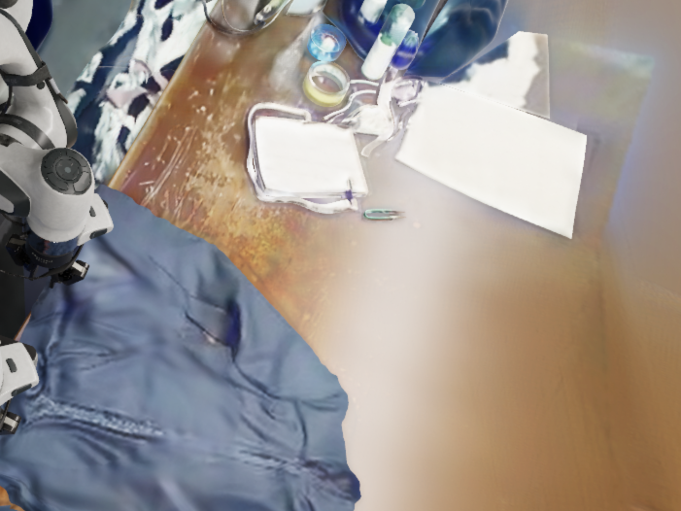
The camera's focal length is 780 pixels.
Order the large white sheet at pixel column 464, row 129 and point column 224, row 344 by distance to the camera: which is closest?
[A] point column 224, row 344
[B] the large white sheet at pixel column 464, row 129
[A]
Depth estimate for the partly covered sheet at pixel column 526, row 74, please.
[A] 6.5 feet
[B] 10.0 feet
[A]
is point column 22, row 235 behind the folded dark blue fabric at pixel column 481, row 2 depth-wise
[A] No
[B] Yes
[A]
Which is nearer to the camera, would you say: point column 40, row 404 or point column 96, row 185?
[A] point column 96, row 185
[B] point column 40, row 404
[B]
Measured from the camera, is point column 121, row 210 farther than point column 267, row 17?
[A] Yes
[B] No
[B]
Estimate how far from the lens point column 175, row 25 is.
[A] 2.6 feet
[B] 9.8 feet
[C] 6.3 feet
[D] 4.1 feet
[C]
Find the distance between the large white sheet at pixel column 464, row 129 and the folded dark blue fabric at pixel column 481, row 2.
[A] 1.2 feet
[B] 2.6 feet
[A]
